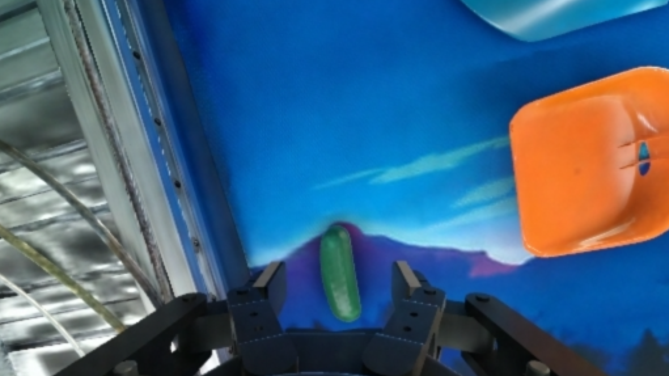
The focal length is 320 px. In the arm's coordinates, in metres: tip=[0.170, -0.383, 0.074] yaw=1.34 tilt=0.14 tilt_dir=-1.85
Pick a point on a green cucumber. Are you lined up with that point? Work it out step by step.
Green cucumber: pixel (334, 240)
Spot straight below the gripper: (355, 241)
Error right in the picture ~ -0.013 m
Error up in the picture ~ 0.006 m
Picture right, in the arm's axes = (cos(yaw), sin(yaw)) = (cos(1.34), sin(1.34)) = (0.229, 0.973)
Picture up, in the arm's axes = (-sin(yaw), cos(yaw)) = (-0.973, 0.229)
Move = error right * picture right + error up * picture up = -0.013 * (0.229, 0.973) + 0.006 * (-0.973, 0.229) = (-0.009, -0.011) m
Goal = tip + move = (0.170, -0.383) + (-0.009, -0.011) = (0.161, -0.394) m
Length of the move = sqrt((-0.009)**2 + (-0.011)**2) = 0.014 m
Lined up (within 0.02 m)? 0.014 < 0.02, so yes
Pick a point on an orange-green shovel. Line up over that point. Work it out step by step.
Orange-green shovel: pixel (566, 169)
Spot straight below the gripper: (355, 241)
Error right in the picture ~ 0.132 m
Error up in the picture ~ 0.057 m
Picture right, in the arm's axes = (cos(yaw), sin(yaw)) = (cos(1.34), sin(1.34)) = (0.229, 0.973)
Picture up, in the arm's axes = (-sin(yaw), cos(yaw)) = (-0.973, 0.229)
Move = error right * picture right + error up * picture up = 0.132 * (0.229, 0.973) + 0.057 * (-0.973, 0.229) = (-0.025, 0.141) m
Goal = tip + move = (0.170, -0.383) + (-0.025, 0.141) = (0.145, -0.242) m
Length of the move = sqrt((-0.025)**2 + 0.141**2) = 0.143 m
Lined up before the move (within 0.02 m)? 0.143 >= 0.02, so no
